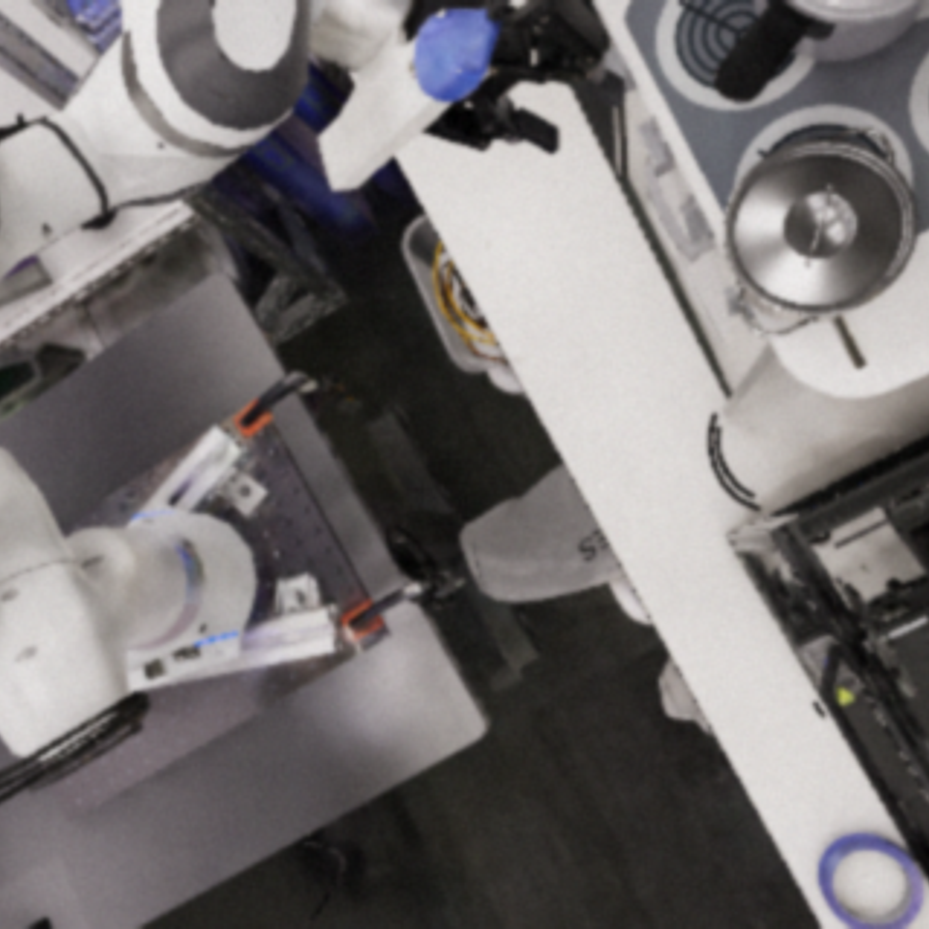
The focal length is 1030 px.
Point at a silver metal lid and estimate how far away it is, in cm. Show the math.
Pixel: (811, 198)
Opposite edges: (820, 139), (820, 316)
Size in the image = 316 - 139 = 177 px
Actual size ≈ 12.1 cm
Distance = focal length × actual size / size in the image = 1030 × 12.1 / 177 = 70.4 cm
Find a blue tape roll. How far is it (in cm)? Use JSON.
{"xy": [907, 910], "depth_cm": 113.2}
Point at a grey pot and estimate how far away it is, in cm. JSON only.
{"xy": [762, 56], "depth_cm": 68.6}
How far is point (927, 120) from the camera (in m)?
0.727
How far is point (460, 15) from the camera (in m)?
0.552
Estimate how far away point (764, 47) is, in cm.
68.5
